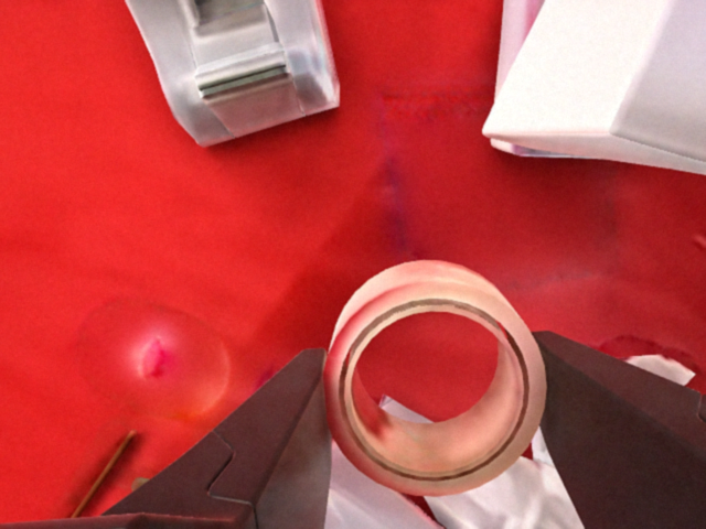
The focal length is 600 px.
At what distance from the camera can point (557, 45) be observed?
0.458 feet

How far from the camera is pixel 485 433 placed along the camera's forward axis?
4.07 inches

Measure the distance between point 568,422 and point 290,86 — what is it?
12.1cm

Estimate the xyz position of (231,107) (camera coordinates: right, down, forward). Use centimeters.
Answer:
(-3.5, -4.6, 17.6)

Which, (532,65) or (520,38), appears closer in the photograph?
(532,65)

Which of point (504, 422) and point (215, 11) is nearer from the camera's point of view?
point (504, 422)

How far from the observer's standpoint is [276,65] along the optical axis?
0.163 metres

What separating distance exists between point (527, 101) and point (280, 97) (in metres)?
0.072

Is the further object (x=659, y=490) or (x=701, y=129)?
(x=701, y=129)

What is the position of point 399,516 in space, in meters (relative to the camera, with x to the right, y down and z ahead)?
(0.015, 0.082, 0.198)

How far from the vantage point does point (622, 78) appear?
0.114 metres

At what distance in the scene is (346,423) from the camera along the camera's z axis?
0.327 feet

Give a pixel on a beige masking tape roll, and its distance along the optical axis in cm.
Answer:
(359,421), 10.0 cm

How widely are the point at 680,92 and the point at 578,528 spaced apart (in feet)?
0.523

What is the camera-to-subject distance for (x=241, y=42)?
0.557 ft

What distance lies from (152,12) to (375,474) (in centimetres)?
13.9

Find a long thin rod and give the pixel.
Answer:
[114, 460]

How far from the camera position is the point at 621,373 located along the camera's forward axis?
0.084 metres

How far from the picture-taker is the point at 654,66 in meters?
0.112
